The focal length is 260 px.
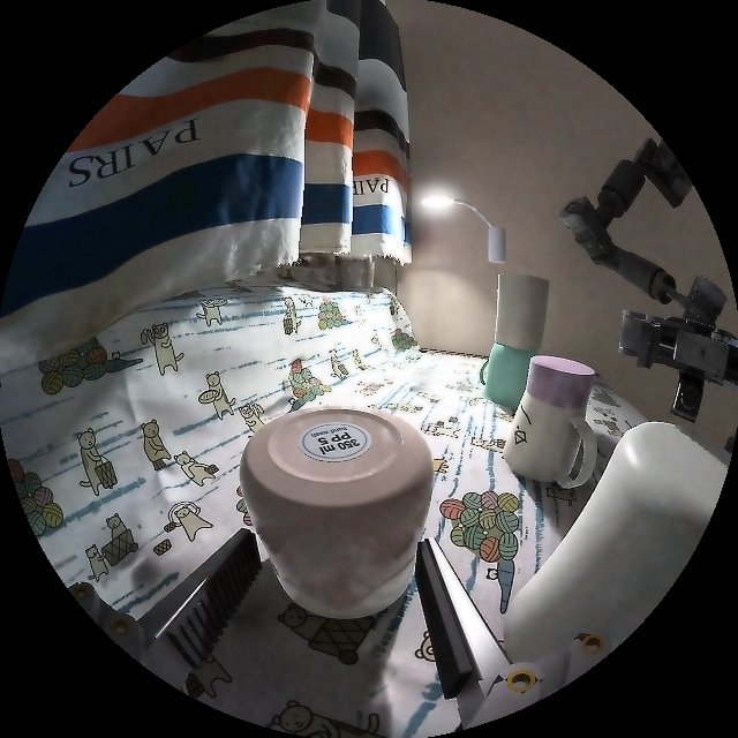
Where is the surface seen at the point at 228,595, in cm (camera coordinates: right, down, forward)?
(-4.8, 7.7, 5.4)

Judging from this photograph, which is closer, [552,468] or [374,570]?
[374,570]

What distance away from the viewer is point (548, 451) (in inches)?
6.95

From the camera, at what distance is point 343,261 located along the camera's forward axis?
1.826ft

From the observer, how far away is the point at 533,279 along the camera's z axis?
0.930 feet

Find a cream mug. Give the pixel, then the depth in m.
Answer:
(540, 450), 0.181 m

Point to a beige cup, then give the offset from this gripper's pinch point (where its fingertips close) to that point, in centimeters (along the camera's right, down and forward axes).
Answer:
[519,293], offset (21.8, -18.2, 20.3)

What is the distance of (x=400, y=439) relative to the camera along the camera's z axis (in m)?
0.100

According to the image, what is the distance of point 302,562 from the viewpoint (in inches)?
2.74

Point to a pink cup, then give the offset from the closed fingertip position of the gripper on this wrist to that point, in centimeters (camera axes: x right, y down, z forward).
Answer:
[336, 519], offset (0.5, -3.6, -2.9)

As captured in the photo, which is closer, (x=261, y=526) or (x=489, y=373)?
(x=261, y=526)

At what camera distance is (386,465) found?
0.277 feet

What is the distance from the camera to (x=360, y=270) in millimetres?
562

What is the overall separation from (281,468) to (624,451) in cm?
11.6

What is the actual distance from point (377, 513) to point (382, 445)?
1.28 inches

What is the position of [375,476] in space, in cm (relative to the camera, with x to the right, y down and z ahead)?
(0.2, 3.5, 7.9)

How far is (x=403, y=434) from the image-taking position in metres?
0.105

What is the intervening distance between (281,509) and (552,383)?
208 millimetres

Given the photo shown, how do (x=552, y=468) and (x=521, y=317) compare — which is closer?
(x=552, y=468)

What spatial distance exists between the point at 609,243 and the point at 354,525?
2.080 feet
